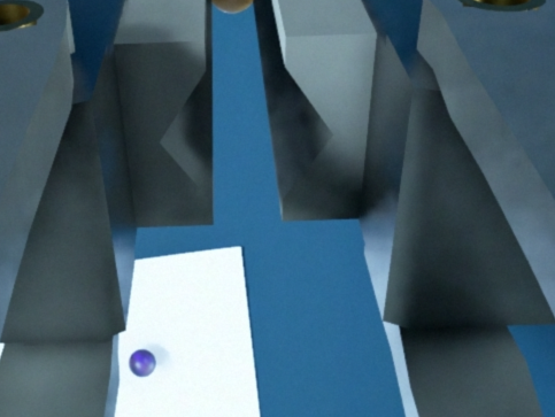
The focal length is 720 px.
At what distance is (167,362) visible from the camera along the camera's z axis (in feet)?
0.69

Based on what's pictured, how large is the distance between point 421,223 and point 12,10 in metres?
0.03

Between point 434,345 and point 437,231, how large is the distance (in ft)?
0.04

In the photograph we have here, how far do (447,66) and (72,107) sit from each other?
2.4 centimetres

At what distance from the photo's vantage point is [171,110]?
63 mm

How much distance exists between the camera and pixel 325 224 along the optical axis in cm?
20.3

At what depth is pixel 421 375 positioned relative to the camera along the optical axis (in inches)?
2.30

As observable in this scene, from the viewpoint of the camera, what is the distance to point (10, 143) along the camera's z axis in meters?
0.03

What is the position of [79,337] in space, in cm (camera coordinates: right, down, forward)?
(-1.6, 1.1, 5.9)

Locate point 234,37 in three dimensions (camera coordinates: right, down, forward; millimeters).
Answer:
(-11, -44, 183)

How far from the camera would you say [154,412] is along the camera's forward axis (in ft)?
0.71

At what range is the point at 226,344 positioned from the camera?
0.689ft

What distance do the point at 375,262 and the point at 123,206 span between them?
2.2 centimetres

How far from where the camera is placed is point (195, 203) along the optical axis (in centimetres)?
6.9

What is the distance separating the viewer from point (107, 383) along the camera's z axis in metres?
0.06

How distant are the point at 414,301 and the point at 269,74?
0.04 meters

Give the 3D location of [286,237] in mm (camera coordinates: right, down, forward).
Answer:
(2, 8, 203)
